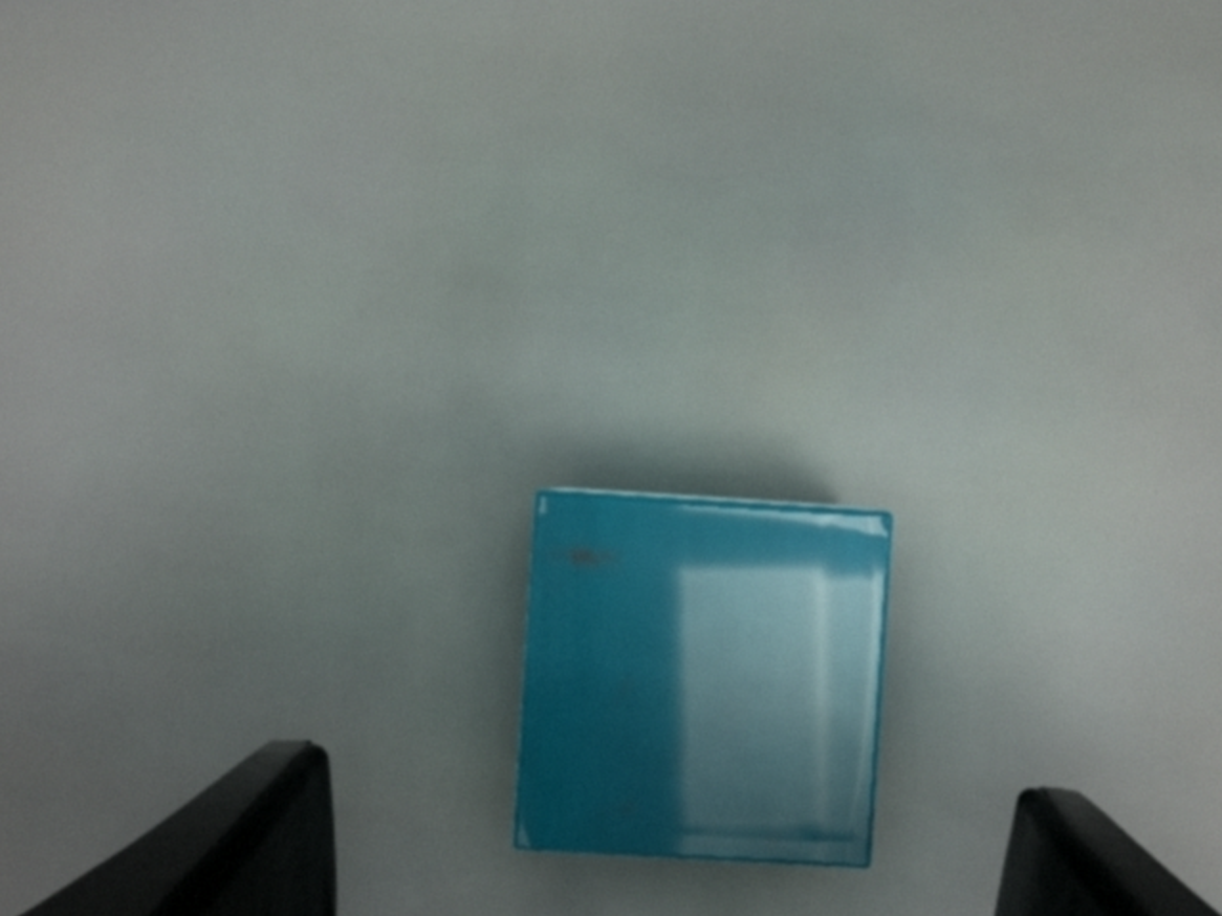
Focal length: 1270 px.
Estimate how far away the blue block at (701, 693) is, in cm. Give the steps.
Physical span ≈ 4.0 cm
Opposite edges: (691, 860), (714, 497)
Span in the image = √((714 - 691)² + (860 - 497)²) = 364 px
Distance from the camera = focal length × physical span / span in the image = 1270 × 4.0 / 364 = 14.0 cm
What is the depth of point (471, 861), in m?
0.177
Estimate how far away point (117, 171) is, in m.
0.175
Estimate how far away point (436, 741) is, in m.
0.176
